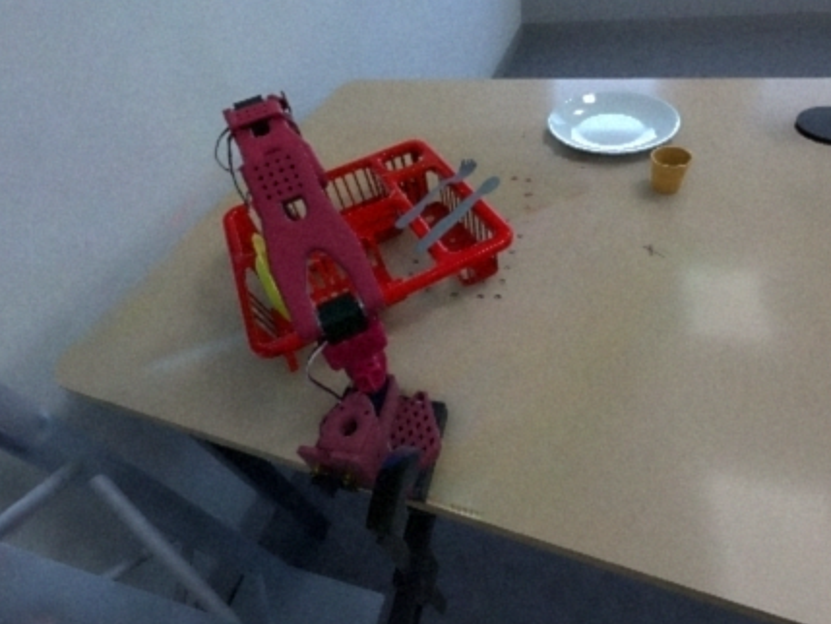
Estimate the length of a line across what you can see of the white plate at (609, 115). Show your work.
True size ≈ 19.6 cm
Edges: (548, 122), (679, 122)
Size in pixels = 679 - 548 = 131 px
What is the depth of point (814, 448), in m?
0.363
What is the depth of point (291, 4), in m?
0.964
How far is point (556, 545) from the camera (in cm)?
34.3
